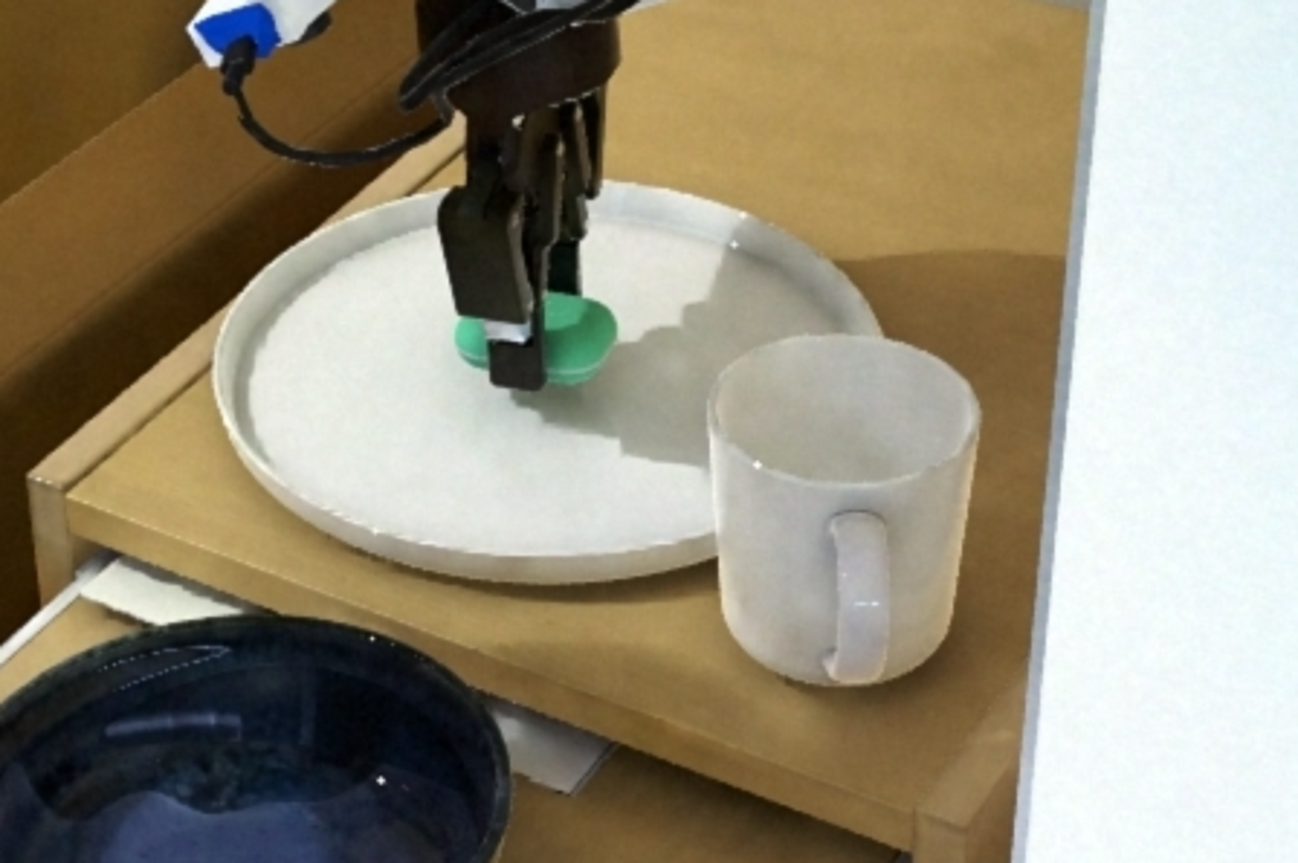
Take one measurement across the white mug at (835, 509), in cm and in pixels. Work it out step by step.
Real size ≈ 8.5 cm
Opposite edges: (715, 509), (967, 509)
Size in pixels = 967 − 715 = 252 px
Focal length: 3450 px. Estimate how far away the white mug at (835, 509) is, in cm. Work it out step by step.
Depth = focal length × real size ÷ size in pixels = 3450 × 8.5 ÷ 252 = 116.4 cm
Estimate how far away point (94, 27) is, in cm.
175.6
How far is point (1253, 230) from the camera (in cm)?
71.1
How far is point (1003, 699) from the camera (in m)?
1.188
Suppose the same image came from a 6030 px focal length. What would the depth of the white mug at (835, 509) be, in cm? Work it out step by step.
Depth = focal length × real size ÷ size in pixels = 6030 × 8.5 ÷ 252 = 203.4 cm
